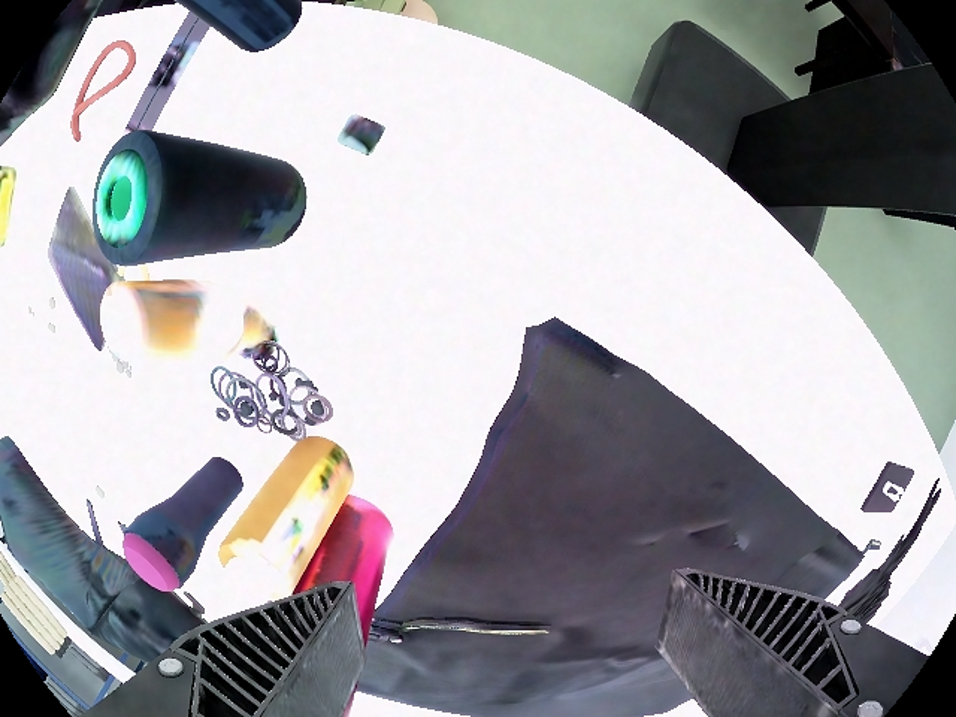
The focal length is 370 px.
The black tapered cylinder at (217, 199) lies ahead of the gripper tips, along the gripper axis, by 1.4 cm.
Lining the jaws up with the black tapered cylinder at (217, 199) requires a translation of 10.6 cm to the left and 13.2 cm up.
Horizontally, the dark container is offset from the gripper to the left.
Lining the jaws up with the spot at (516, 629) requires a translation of 3.3 cm to the right and 17.9 cm down.
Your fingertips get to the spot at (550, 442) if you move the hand 4.3 cm to the right, 2.7 cm up and 14.6 cm forward.
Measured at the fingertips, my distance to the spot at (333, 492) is 15.1 cm.
